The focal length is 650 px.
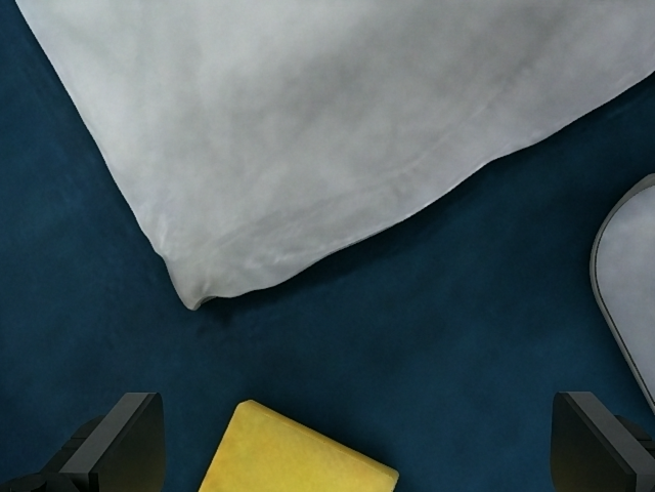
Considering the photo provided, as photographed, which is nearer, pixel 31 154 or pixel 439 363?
pixel 439 363

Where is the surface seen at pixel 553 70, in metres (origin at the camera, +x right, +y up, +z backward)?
(0.094, 0.073, -0.274)

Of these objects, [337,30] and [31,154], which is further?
[31,154]

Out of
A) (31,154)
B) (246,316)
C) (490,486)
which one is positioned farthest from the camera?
(31,154)

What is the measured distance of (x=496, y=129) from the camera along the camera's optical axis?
27.4 centimetres

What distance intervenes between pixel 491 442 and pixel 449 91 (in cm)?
14.7

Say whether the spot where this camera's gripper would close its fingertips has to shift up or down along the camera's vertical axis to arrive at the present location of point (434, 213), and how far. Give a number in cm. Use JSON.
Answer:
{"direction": "up", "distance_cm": 5.4}

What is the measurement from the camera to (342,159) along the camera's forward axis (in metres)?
0.276

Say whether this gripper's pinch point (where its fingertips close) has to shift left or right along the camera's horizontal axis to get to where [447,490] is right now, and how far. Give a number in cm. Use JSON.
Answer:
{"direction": "right", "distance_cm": 4.2}

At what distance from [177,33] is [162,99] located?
32mm

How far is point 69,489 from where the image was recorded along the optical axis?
0.100 m

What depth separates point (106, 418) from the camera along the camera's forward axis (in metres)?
0.127

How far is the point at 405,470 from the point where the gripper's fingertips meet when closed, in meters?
0.133

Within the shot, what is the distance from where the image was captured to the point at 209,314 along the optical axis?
290mm

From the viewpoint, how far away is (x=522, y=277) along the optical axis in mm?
274

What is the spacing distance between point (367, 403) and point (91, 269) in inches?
5.50

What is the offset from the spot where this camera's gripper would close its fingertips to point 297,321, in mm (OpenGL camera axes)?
(-20, 7, -135)

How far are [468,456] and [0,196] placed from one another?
0.245 m

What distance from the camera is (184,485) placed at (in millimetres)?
280

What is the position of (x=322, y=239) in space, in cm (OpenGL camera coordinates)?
(-0.2, 0.3, -26.9)

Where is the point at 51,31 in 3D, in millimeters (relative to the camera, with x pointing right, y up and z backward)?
(-132, 103, -313)

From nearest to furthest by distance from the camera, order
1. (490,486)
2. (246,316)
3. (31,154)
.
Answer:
(490,486) < (246,316) < (31,154)

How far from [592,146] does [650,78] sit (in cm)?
3.8

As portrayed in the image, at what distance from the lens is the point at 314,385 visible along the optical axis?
279 millimetres

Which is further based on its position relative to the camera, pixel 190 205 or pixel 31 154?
pixel 31 154

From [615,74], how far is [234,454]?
0.716ft

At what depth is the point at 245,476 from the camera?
0.249m
